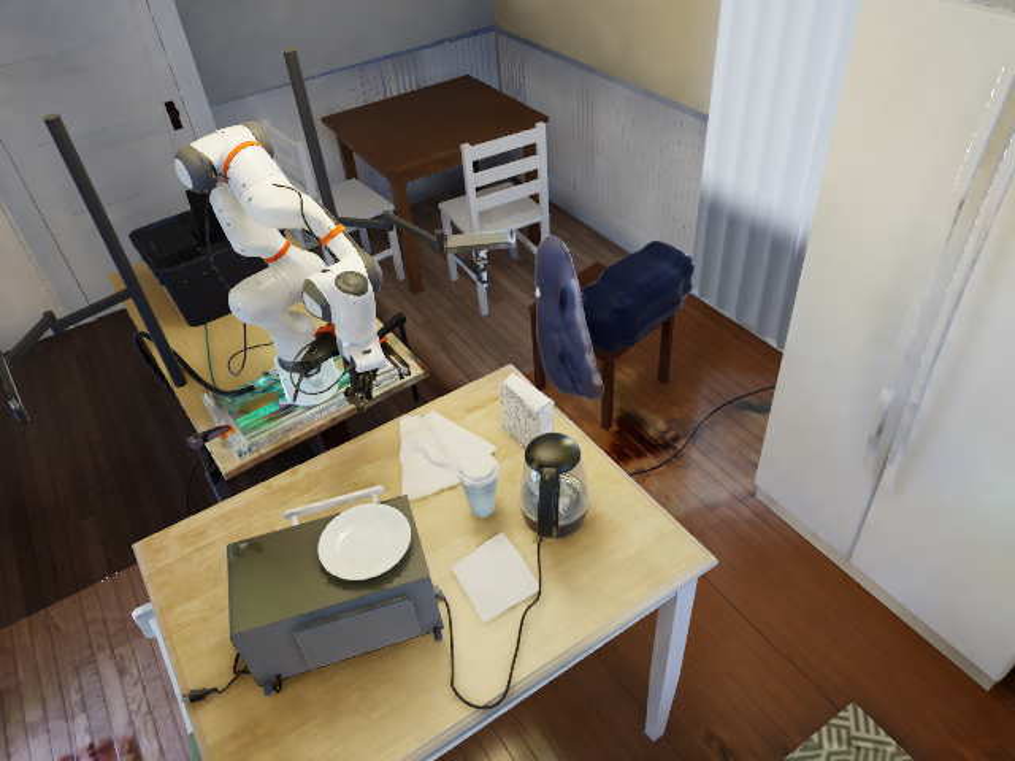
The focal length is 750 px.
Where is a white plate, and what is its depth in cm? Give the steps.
Position in the image: (354, 536)
Edge pixels: (319, 542), (408, 542)
Size in the image = 408 - 319 = 89 px
True size ≈ 17.0 cm
Depth = focal length × true size / size in the image = 750 × 17.0 / 89 = 143.3 cm
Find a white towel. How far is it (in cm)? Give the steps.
Position in the image: (436, 446)
Edge pixels: (399, 456), (494, 451)
Size in the image = √((494 - 399)² + (456 - 451)²) = 95 px
True size ≈ 23.4 cm
Depth = focal length × true size / size in the image = 750 × 23.4 / 95 = 184.7 cm
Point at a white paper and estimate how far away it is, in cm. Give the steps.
Position in the image: (489, 577)
Edge pixels: (466, 593), (523, 560)
Size in the image = √((523 - 466)² + (593 - 560)²) = 66 px
True size ≈ 13.9 cm
Depth = focal length × true size / size in the image = 750 × 13.9 / 66 = 158.0 cm
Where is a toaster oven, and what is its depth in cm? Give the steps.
Position in the image: (335, 615)
Edge pixels: (228, 618), (424, 556)
Size in the image = √((424 - 228)² + (618 - 556)²) = 206 px
True size ≈ 35.5 cm
Depth = focal length × true size / size in the image = 750 × 35.5 / 206 = 129.2 cm
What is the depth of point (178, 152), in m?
1.605
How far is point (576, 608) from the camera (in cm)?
151.6
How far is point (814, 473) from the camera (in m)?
2.448
